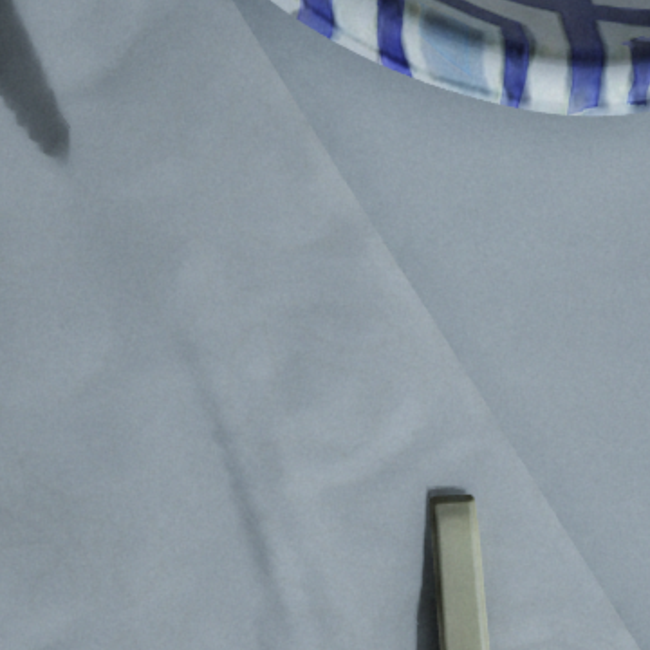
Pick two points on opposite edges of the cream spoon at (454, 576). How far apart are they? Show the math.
Actual span: about 1.2 cm
Endpoints: (435, 578), (483, 574)
Span in the image = sqrt((483 - 435)^2 + (578 - 574)^2) = 48 px
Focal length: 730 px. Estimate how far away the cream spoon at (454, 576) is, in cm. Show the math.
Depth = focal length * actual span / span in the image = 730 * 1.2 / 48 = 18.2 cm
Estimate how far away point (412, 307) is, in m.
0.160
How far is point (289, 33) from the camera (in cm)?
14.7
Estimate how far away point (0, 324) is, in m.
0.164
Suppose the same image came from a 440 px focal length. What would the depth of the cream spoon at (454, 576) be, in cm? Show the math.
Depth = focal length * actual span / span in the image = 440 * 1.2 / 48 = 11.0 cm
